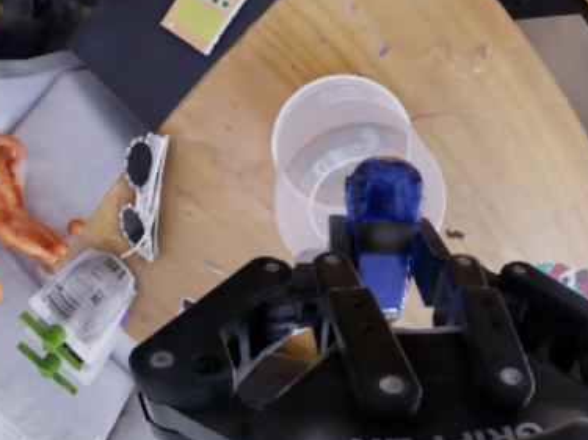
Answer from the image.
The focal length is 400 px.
- What's the distance between the gripper's fingertips and the white sunglasses at pixel x=148, y=168? No need to be exact.
- ~22 cm
